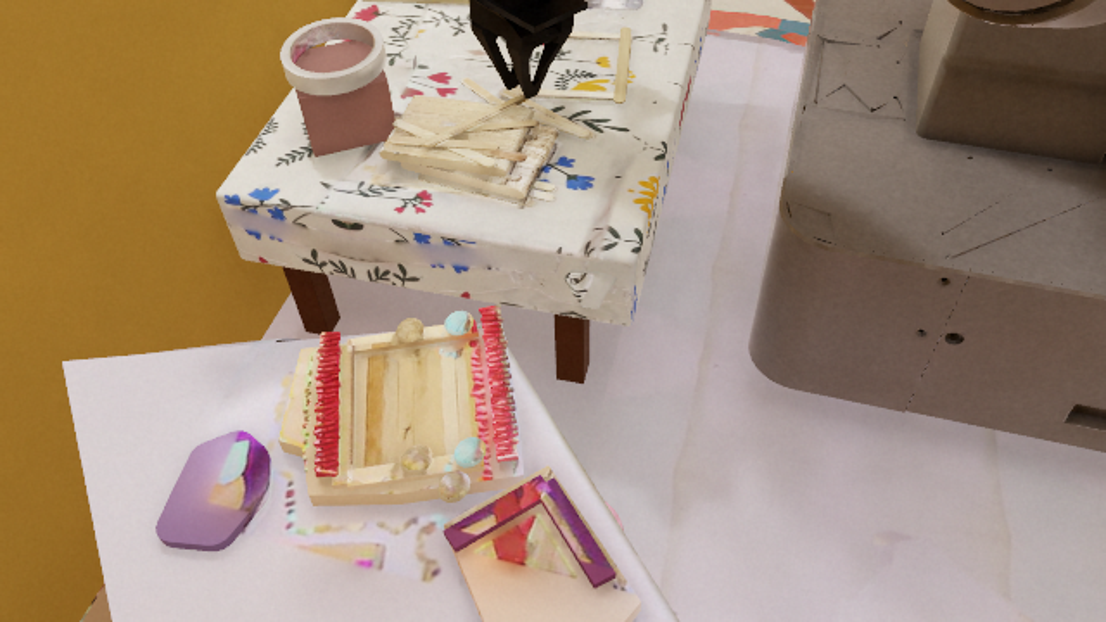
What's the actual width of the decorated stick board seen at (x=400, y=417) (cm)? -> Approx. 15.0 cm
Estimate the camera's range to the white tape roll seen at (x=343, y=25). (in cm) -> Approx. 86.2 cm
